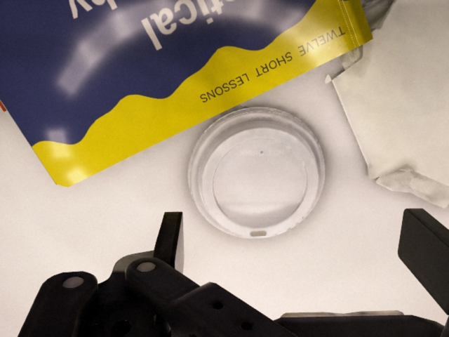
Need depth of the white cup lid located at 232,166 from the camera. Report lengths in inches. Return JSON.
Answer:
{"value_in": 10.0}
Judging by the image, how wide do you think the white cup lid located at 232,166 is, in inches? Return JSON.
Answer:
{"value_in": 3.5}
